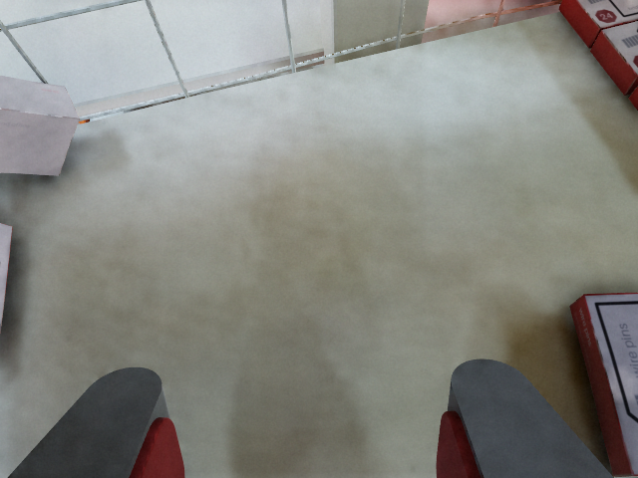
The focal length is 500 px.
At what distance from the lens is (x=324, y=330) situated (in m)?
0.22

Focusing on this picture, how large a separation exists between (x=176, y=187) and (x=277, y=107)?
7.1cm

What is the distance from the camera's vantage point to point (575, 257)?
8.94 inches

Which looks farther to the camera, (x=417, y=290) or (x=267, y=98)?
(x=267, y=98)

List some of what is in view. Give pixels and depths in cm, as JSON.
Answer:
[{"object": "wire grid", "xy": [123, 109], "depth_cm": 28.2}]

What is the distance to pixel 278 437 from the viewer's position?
0.20m

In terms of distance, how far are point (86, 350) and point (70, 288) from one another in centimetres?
3.2

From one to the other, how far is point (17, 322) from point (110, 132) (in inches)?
4.26

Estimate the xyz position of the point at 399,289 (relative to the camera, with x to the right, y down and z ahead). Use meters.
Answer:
(0.036, 0.022, 0.224)

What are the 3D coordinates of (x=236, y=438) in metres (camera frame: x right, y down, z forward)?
(-0.033, 0.079, 0.198)

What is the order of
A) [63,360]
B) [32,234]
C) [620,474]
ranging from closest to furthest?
1. [620,474]
2. [63,360]
3. [32,234]

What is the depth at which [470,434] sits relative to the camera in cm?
10.9

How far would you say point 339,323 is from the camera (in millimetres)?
218

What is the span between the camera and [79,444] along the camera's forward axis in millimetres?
110

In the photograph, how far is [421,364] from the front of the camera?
208mm

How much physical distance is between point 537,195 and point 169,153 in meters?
0.19

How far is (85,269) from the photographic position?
9.25 inches

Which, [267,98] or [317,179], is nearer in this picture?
[317,179]
